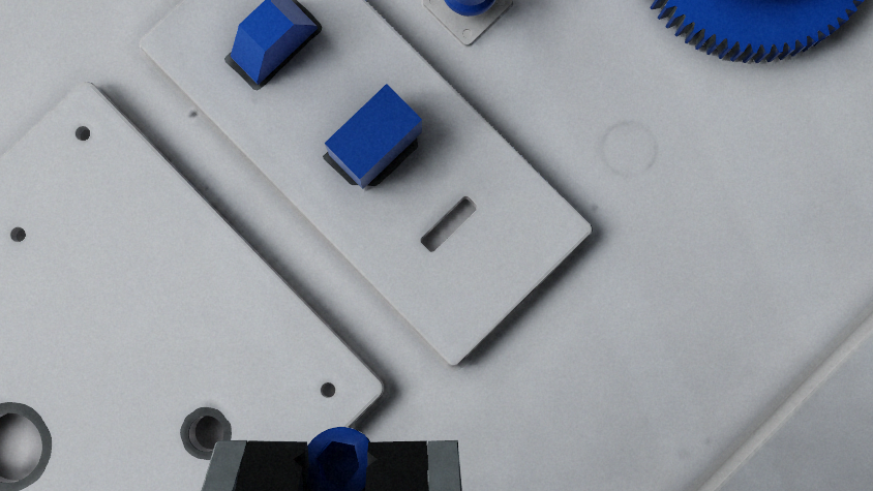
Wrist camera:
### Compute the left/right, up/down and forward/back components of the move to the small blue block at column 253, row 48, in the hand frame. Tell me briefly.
Travel 2.6 centimeters left, 4.7 centimeters up and 11.5 centimeters forward.

